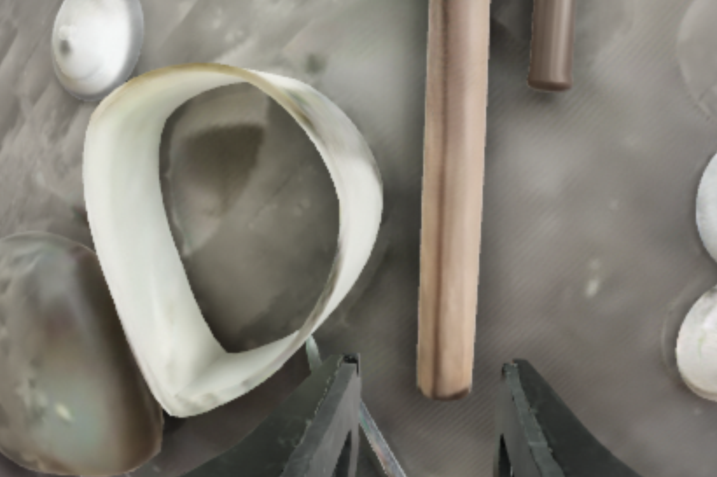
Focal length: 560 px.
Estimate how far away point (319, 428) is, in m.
0.066
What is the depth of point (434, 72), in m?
0.096
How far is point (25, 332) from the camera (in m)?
0.096
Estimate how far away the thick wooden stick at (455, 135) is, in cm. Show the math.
Physical span ≈ 1.0 cm
Edge pixels: (425, 134), (484, 136)
Span in the image = sqrt((484 - 425)^2 + (136 - 134)^2) = 59 px
Depth = focal length * physical span / span in the image = 560 * 1.0 / 59 = 9.5 cm
